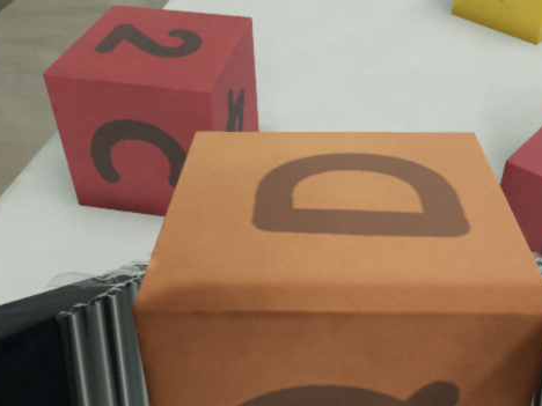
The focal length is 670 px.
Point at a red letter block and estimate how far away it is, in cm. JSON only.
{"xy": [174, 80], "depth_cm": 18.9}
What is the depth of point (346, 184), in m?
0.103
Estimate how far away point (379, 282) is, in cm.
8.3
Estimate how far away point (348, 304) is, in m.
0.079
